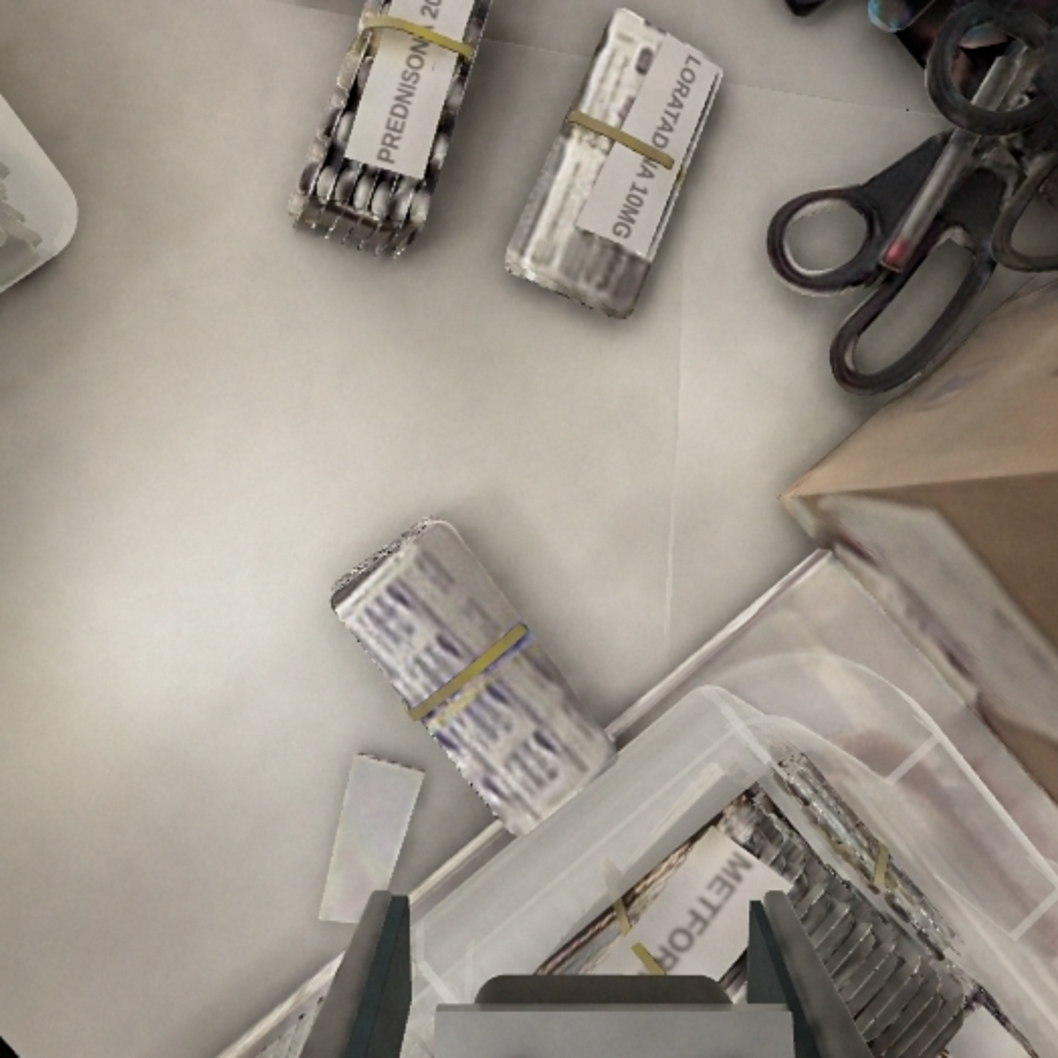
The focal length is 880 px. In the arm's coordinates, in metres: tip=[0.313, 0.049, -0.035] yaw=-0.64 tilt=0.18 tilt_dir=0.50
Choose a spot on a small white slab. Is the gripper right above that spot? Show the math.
Small white slab: at (372, 808)
Going straight down, the gripper lands at: (561, 869)
Error right in the picture ≈ -0.055 m
Error up in the picture ≈ -0.022 m, after correcting for the viewing angle (in raw pixels, the point is above the landing spot)
Picture right, in the arm's axes = (cos(yaw), sin(yaw)) = (cos(-0.64), sin(-0.64)) = (0.802, -0.597)
Picture up, in the arm's axes = (-sin(yaw), cos(yaw)) = (0.597, 0.802)
Move = error right · picture right + error up · picture up = -0.055 · (0.802, -0.597) + (-0.022) · (0.597, 0.802) = (-0.057, 0.015) m
New position = tip + move = (0.313, 0.049) + (-0.057, 0.015) = (0.256, 0.064) m
Length of the move = √((-0.057)² + 0.015²) = 0.059 m
Lined up (within 0.02 m)? 0.059 ≥ 0.02, so no
